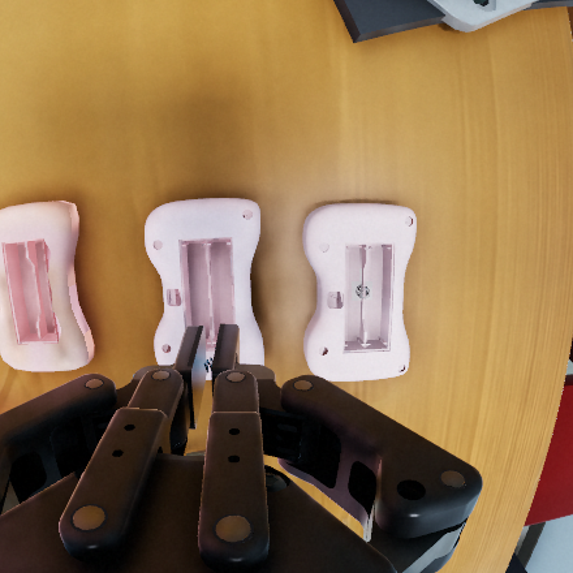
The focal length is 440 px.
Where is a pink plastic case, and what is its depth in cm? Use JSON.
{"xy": [354, 354], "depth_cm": 20.1}
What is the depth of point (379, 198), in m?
0.198
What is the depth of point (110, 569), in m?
0.064
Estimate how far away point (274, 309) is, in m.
0.213
